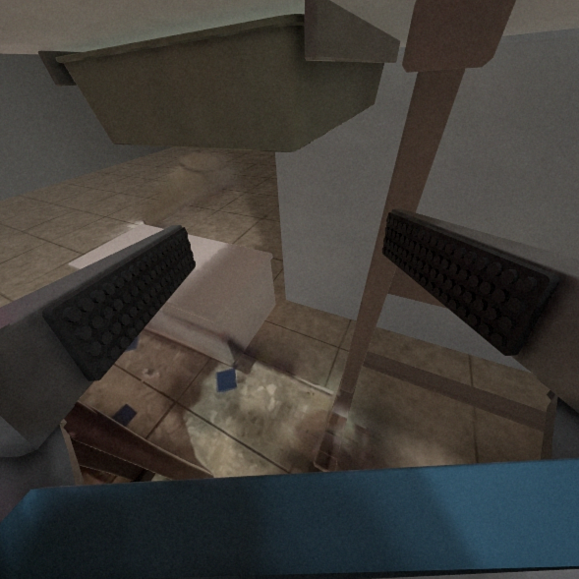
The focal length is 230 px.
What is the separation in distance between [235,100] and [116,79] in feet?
0.335

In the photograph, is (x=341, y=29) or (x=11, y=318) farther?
(x=341, y=29)

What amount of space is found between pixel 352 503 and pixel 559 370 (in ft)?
0.182

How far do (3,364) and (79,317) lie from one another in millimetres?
13

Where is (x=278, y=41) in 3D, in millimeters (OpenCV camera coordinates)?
(-6, -125, 120)

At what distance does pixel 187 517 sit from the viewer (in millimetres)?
15

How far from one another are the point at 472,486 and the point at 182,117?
0.226 meters

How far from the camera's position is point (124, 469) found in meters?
0.351

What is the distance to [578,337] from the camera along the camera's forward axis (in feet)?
0.137

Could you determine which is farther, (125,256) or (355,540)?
(125,256)

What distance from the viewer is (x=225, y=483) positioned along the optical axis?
0.054 ft

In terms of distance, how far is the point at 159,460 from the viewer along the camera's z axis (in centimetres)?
37.5

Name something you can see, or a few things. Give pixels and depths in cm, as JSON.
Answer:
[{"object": "olive green container", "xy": [240, 103], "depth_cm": 14.7}]

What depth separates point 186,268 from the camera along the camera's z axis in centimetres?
10.4

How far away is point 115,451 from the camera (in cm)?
30.0

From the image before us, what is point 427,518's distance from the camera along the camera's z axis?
0.048ft

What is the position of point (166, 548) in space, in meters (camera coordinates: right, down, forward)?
(-0.008, 0.017, 0.014)

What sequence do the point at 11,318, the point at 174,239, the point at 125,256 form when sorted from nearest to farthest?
the point at 11,318
the point at 125,256
the point at 174,239
